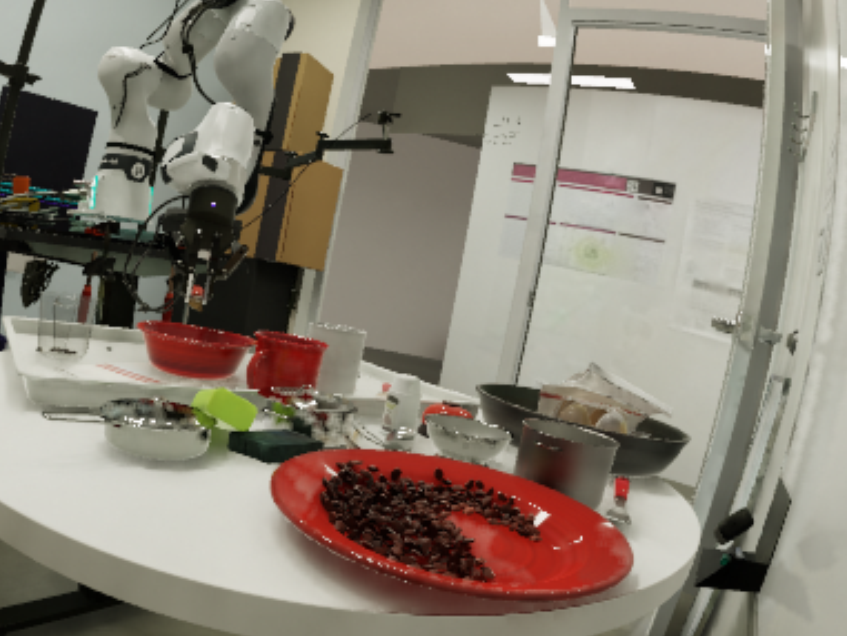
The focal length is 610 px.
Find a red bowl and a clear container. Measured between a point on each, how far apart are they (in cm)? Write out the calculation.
Red bowl: pixel (221, 354), depth ~ 74.0 cm
Clear container: pixel (63, 330), depth ~ 68.9 cm
Difference across the image ~ 19.7 cm
Depth difference = 74.0 - 68.9 = 5.1 cm
Straight-line distance = sqrt(difference across the image**2 + depth difference**2) = sqrt(19.7**2 + 5.1**2) = 20.3 cm
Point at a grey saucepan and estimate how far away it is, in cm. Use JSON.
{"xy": [565, 456], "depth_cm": 50.5}
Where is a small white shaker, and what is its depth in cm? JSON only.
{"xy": [405, 412], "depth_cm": 68.8}
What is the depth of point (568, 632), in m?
0.34
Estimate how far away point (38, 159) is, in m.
1.47
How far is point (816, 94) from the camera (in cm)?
122.4
